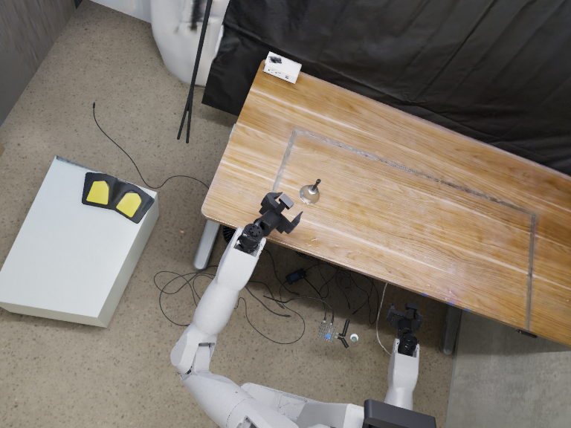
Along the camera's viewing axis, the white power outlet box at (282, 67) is 6.1 feet out.
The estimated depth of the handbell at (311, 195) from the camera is 5.5 feet.
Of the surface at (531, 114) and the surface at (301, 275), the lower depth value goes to the surface at (531, 114).
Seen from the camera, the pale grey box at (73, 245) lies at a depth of 6.7 feet.
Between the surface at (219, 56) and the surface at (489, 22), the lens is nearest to the surface at (489, 22).
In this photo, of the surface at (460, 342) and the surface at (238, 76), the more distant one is the surface at (460, 342).
